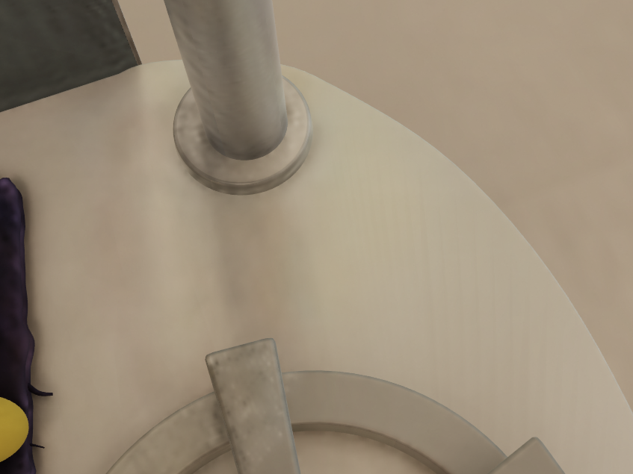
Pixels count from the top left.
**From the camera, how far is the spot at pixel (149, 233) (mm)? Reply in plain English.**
From the viewpoint of this photo, the spot at pixel (149, 233) is 271 mm away.

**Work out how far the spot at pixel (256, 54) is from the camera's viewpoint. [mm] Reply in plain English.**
The distance from the camera to the spot at pixel (256, 54) is 224 mm.

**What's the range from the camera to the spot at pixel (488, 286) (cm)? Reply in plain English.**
Along the camera's viewing axis, the spot at pixel (488, 286) is 26.2 cm out.

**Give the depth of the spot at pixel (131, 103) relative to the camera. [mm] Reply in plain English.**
The spot at pixel (131, 103) appears at a camera distance of 287 mm.

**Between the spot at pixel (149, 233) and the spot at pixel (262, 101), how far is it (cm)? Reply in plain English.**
From the spot at pixel (262, 101) to the spot at pixel (149, 233) it is 5.5 cm.

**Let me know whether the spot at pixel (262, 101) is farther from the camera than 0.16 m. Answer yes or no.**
yes

